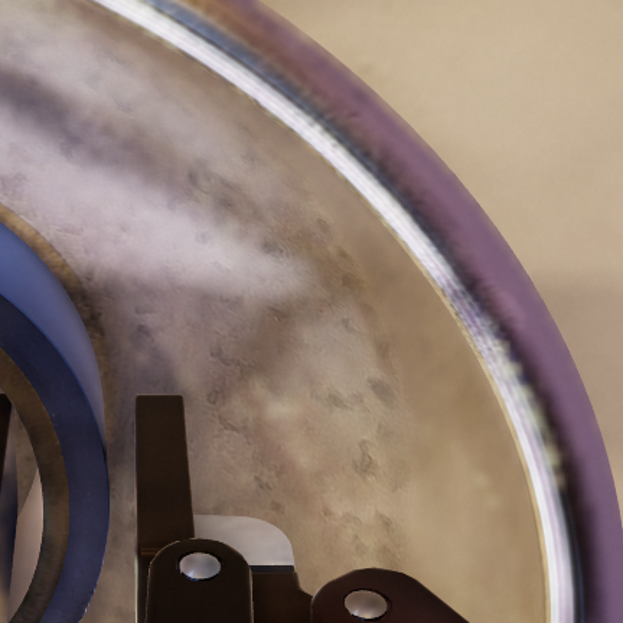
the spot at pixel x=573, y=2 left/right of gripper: right
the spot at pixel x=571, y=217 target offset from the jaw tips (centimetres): right by 8, then up by 3, then forward by 2
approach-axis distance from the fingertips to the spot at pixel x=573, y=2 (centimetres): 2
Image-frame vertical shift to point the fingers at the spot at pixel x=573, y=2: up
